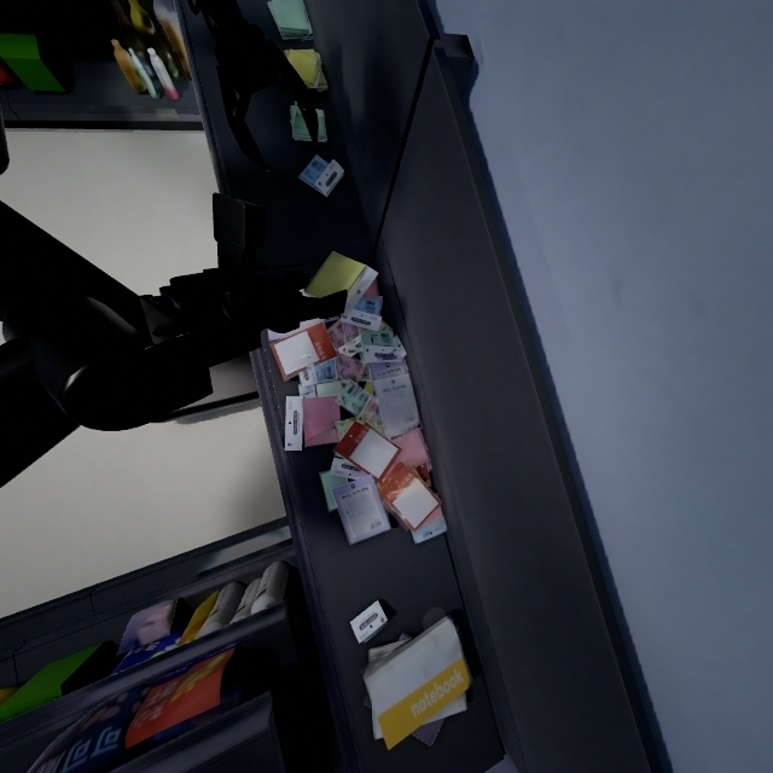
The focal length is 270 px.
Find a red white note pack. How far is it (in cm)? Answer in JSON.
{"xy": [381, 451], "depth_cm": 58.3}
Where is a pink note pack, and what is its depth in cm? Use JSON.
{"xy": [412, 447], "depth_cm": 61.0}
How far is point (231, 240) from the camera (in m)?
0.290
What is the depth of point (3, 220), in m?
0.487
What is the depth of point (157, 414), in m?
0.240
